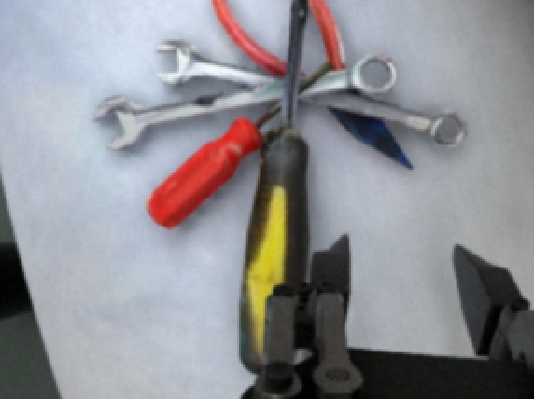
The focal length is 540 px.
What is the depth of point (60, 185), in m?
0.291
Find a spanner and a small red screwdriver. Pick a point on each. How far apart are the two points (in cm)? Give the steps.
Spanner: at (195, 107), depth ≈ 26.8 cm
Small red screwdriver: at (219, 166), depth ≈ 25.4 cm
Offset across the image ≈ 3.3 cm
Depth offset = 26.8 − 25.4 = 1.4 cm
Total distance = √(offset across the image² + depth offset²) = √(3.3² + 1.4²) = 3.6 cm
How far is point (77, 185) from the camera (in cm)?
28.9
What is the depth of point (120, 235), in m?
0.284
